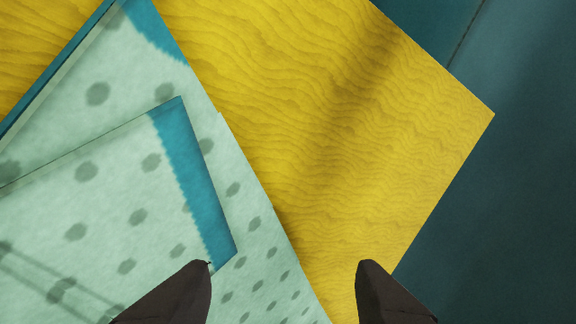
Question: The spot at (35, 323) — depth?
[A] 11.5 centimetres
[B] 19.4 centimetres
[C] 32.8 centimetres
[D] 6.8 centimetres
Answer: B

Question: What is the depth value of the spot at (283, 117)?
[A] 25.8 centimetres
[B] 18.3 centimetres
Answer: A

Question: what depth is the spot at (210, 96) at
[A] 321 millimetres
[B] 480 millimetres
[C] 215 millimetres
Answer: C

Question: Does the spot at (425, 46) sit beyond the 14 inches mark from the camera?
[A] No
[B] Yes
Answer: B

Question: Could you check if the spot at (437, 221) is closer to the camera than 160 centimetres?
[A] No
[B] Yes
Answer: B

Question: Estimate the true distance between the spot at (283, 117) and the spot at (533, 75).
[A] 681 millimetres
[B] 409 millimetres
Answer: B

